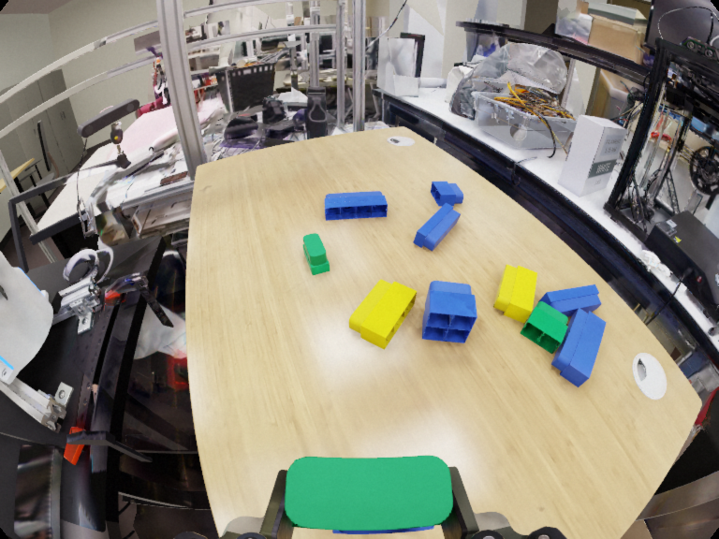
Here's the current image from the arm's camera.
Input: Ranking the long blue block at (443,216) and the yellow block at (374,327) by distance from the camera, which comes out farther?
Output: That's the long blue block.
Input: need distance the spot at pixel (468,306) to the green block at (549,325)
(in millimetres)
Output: Approximately 143 mm.
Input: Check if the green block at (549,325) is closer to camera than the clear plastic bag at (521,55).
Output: Yes.
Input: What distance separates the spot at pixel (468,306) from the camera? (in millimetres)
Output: About 375 mm from the camera.
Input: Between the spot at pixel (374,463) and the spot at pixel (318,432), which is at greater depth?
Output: The spot at pixel (318,432), it's more distant.
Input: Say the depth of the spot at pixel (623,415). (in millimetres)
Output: The camera is 294 mm from the spot at pixel (623,415).
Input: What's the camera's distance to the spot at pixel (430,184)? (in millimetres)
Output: Somewhere near 727 mm.
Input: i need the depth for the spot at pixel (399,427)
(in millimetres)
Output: About 325 mm from the camera.
